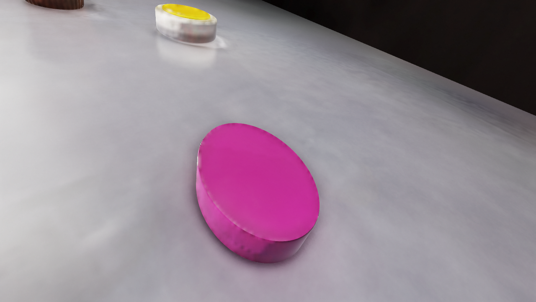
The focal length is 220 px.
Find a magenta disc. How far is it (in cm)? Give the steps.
Pixel: (239, 188)
Endpoints: (197, 155), (310, 232)
Apparent span = √((310 - 197)² + (232 - 155)²) = 137 px
Physical span ≈ 4.6 cm
Distance from the camera = focal length · physical span / apparent span = 220 · 4.6 / 137 = 7.4 cm
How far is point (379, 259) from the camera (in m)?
0.083
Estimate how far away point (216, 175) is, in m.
0.075
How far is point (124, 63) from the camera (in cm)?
14.8
